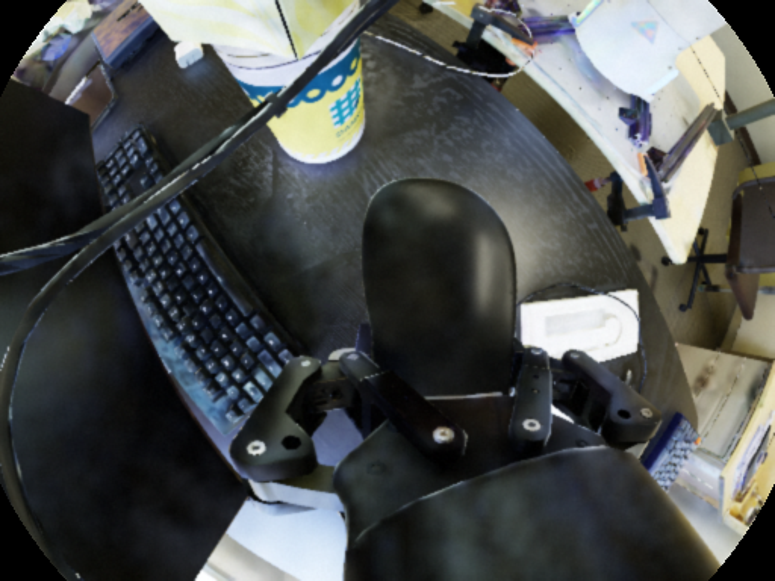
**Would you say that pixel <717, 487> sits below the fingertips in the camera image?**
yes

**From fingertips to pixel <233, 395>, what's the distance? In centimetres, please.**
24.5cm

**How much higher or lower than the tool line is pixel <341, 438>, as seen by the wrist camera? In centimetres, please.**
down 19.9cm

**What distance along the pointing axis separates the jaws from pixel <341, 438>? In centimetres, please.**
11.7cm

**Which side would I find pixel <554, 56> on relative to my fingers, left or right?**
right

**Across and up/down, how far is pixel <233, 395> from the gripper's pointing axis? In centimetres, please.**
left 19.4cm / down 12.0cm

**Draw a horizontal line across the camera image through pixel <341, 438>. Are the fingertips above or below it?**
above

